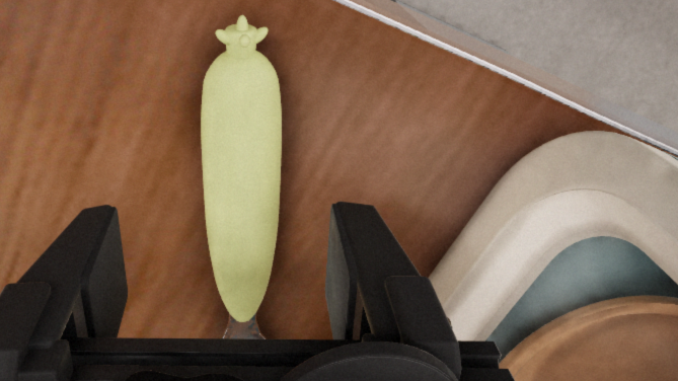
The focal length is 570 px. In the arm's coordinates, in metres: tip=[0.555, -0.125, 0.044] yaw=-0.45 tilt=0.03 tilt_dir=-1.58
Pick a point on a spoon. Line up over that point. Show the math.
Spoon: pixel (231, 119)
Where the gripper would land: (230, 194)
Offset right in the picture ~ 0.001 m
Offset up in the picture ~ 0.023 m
Picture right, in the arm's axes = (cos(yaw), sin(yaw)) = (cos(-0.45), sin(-0.45)) = (0.900, -0.435)
Picture up, in the arm's axes = (-sin(yaw), cos(yaw)) = (0.435, 0.900)
Move = offset right * picture right + offset up * picture up = 0.001 * (0.900, -0.435) + 0.023 * (0.435, 0.900) = (0.011, 0.020) m
New position = tip + move = (0.555, -0.125) + (0.011, 0.020) = (0.566, -0.105) m
Length of the move = sqrt(0.011**2 + 0.020**2) = 0.023 m
Lined up before moving (within 0.02 m)? 0.023 >= 0.02, so no
